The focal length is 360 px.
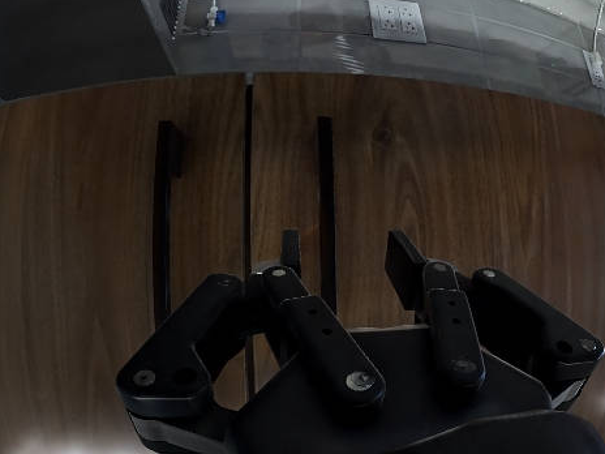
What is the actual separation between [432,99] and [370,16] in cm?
49.6

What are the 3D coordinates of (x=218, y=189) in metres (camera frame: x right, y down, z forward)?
(-0.059, -0.026, 0.249)

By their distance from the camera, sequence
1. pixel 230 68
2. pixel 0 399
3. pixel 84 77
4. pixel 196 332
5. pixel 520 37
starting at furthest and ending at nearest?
pixel 520 37 → pixel 230 68 → pixel 84 77 → pixel 0 399 → pixel 196 332

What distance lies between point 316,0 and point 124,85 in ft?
1.802

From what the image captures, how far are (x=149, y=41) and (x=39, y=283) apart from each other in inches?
14.37

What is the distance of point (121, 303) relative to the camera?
0.778 ft

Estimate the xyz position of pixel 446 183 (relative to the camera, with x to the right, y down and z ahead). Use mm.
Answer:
(111, -34, 262)

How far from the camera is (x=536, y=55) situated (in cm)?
67.6

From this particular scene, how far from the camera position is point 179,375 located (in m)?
0.077

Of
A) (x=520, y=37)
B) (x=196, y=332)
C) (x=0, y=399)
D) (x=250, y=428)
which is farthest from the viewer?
(x=520, y=37)

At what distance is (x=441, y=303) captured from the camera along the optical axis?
9.7 centimetres

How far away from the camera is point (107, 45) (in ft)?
1.376

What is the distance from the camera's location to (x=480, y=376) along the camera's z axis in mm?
70

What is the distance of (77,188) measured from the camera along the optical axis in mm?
241

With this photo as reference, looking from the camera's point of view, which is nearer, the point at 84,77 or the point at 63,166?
the point at 63,166

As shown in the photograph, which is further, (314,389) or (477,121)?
(477,121)

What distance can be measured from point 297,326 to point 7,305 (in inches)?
11.31

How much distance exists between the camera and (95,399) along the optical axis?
228 mm

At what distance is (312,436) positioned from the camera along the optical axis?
0.064 metres

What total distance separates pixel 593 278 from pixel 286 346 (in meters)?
0.331

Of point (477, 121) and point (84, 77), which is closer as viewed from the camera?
point (477, 121)

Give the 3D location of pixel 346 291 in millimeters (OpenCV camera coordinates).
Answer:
(31, 45, 250)

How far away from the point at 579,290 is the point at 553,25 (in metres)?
0.845
